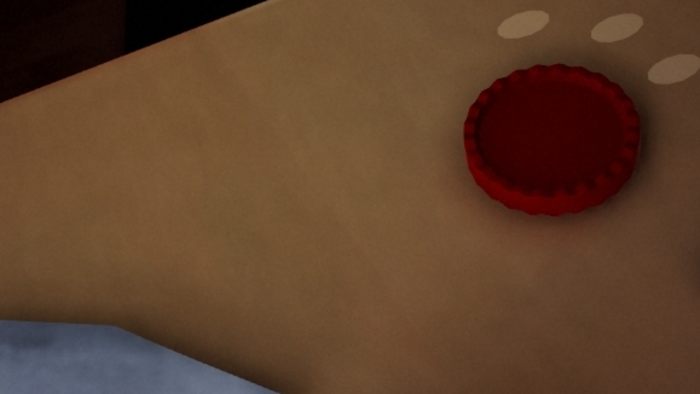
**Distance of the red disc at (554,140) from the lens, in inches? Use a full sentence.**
From the viewpoint of this photo, the red disc at (554,140) is 11.1 in away.

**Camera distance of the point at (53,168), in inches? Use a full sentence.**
As far as I can tell, the point at (53,168) is 11.9 in from the camera.

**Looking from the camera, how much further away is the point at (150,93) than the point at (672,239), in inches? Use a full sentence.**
The difference in camera distance, the point at (150,93) minus the point at (672,239), is 1.6 in.

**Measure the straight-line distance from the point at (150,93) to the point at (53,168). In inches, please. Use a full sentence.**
The direct distance between the point at (150,93) and the point at (53,168) works out to 1.0 in.

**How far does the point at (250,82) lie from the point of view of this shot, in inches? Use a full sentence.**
The point at (250,82) sits 12.1 in from the camera.

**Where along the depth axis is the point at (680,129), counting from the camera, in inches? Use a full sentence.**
The range from the camera to the point at (680,129) is 11.2 in.

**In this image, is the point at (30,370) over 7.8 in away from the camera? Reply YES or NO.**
YES.

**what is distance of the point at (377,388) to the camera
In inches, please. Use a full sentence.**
From the lens, the point at (377,388) is about 10.2 in away.

